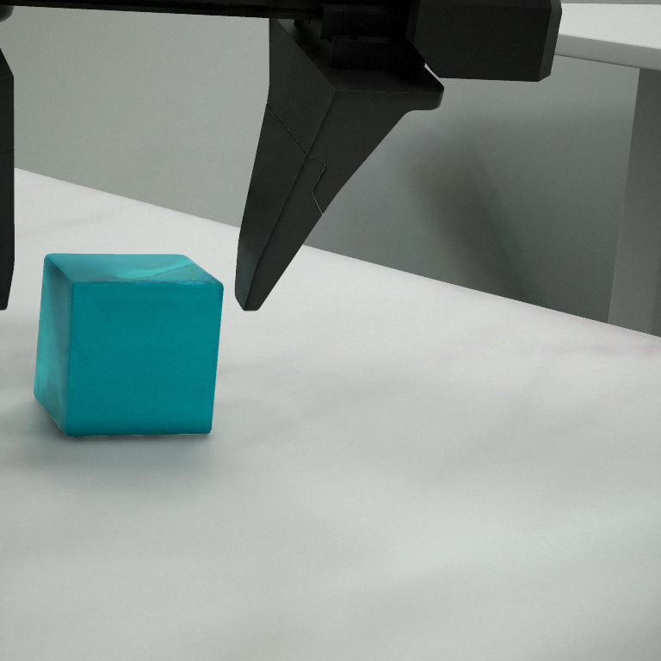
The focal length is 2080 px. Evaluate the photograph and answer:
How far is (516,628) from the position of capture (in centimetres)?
41.5

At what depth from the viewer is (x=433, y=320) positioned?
67.3 centimetres

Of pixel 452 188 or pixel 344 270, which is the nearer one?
pixel 344 270

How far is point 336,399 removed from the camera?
0.566m

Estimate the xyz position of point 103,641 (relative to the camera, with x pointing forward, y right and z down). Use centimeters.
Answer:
(38.3, -4.2, 5.7)

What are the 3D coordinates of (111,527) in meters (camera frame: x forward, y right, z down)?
(0.446, -0.047, 0.042)

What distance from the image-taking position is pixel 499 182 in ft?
7.549

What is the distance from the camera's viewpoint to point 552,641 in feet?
1.357

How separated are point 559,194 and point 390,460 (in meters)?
1.881

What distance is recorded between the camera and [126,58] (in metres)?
1.943

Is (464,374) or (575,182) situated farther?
(575,182)

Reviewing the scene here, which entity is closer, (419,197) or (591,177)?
(419,197)

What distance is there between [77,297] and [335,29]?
89 mm

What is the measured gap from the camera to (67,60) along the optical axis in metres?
1.902

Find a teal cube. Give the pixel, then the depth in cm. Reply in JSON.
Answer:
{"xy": [102, 379], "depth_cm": 50.8}

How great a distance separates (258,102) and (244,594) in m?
1.669

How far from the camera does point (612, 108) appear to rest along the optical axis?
2395 millimetres

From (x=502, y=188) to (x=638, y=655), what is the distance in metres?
1.906
